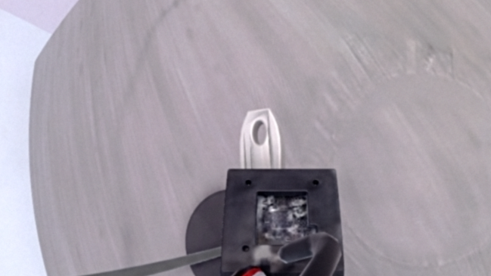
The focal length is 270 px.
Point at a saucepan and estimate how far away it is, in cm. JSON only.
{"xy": [250, 151], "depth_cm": 15.5}
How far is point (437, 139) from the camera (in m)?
0.217
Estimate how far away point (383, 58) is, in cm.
24.3
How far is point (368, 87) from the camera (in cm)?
24.5
